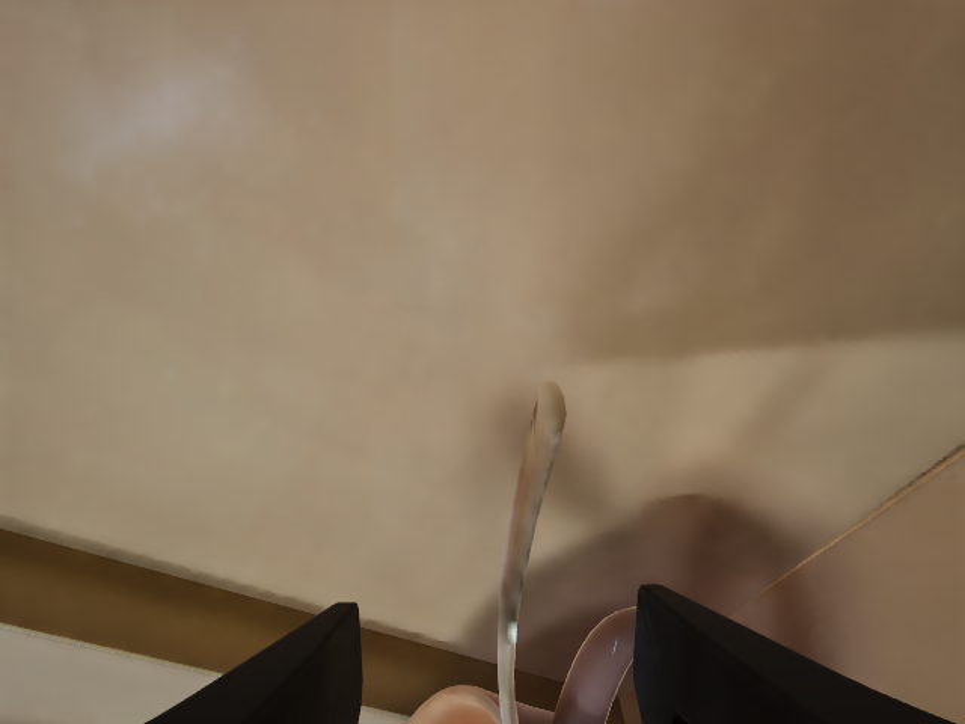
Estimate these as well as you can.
- horizontal and vertical gripper correction for the surface at (612, 644): Right: 3 cm, then down: 4 cm.
- remaining end effector advance to the surface at (585, 664): 4 cm.
- gripper-frame offset to the surface at (600, 720): Right: 2 cm, then down: 5 cm, then forward: 4 cm.
- TCP correction for the surface at (585, 664): Right: 2 cm, then down: 4 cm.
- forward gap from the gripper tips along the gripper's pointing direction to the surface at (612, 644): 4 cm.
